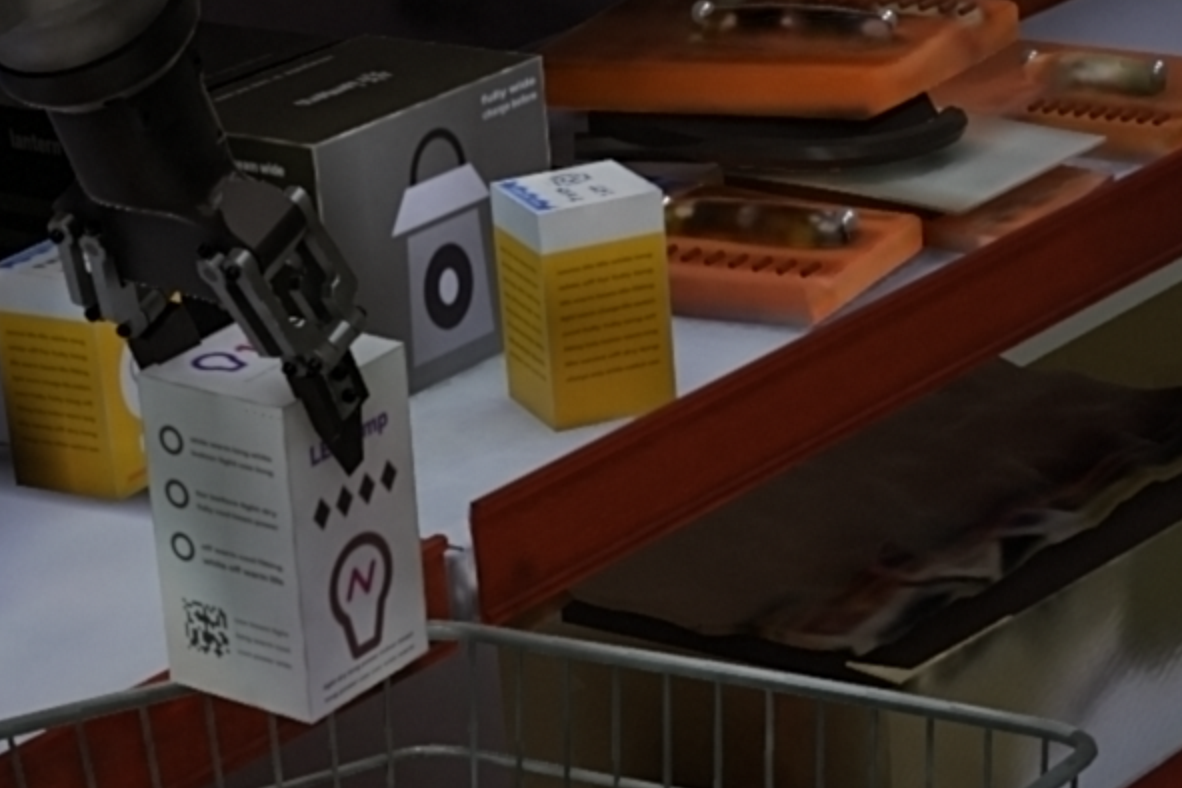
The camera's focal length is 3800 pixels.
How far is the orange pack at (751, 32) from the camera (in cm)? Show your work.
Actual span ~ 22.6 cm
Endpoints: (576, 26), (1011, 42)
Apparent span = sqrt((1011 - 576)**2 + (42 - 26)**2) = 435 px
Distance = focal length * actual span / apparent span = 3800 * 22.6 / 435 = 197.4 cm
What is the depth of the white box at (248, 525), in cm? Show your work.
Actual span ~ 9.2 cm
Endpoints: (154, 533), (417, 512)
Apparent span = sqrt((417 - 154)**2 + (533 - 512)**2) = 264 px
Distance = focal length * actual span / apparent span = 3800 * 9.2 / 264 = 132.4 cm
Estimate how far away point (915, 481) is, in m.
2.092
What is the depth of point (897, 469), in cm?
210.5
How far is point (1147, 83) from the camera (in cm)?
199.0
